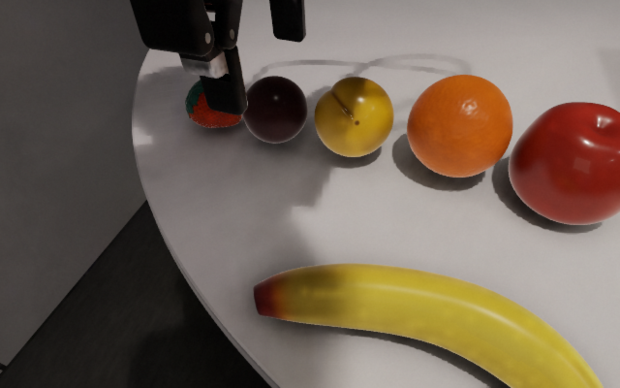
Operator: The yellow banana @ 480,316 — depth?
Robot: around 0.176 m
Operator: How much farther from the viewer is the yellow peach @ 340,119 than the big red fruit @ 572,161?
Robot: around 0.044 m
Operator: I want to know how far the yellow banana @ 480,316 is from the big red fruit @ 572,161.
Robot: around 0.115 m
